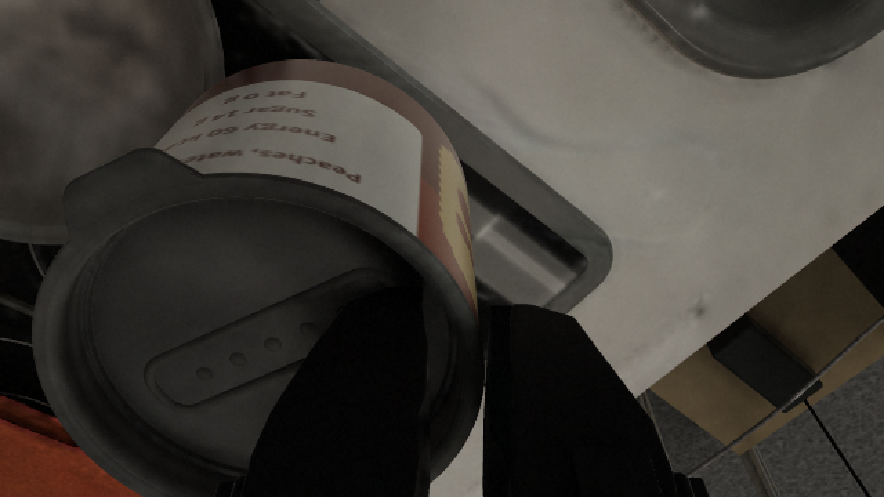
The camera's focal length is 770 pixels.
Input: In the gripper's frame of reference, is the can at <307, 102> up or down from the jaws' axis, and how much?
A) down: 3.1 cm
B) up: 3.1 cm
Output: B
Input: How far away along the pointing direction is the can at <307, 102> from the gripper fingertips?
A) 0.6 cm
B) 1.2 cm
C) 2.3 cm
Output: C
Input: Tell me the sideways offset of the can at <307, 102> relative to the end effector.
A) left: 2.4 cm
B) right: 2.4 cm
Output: A
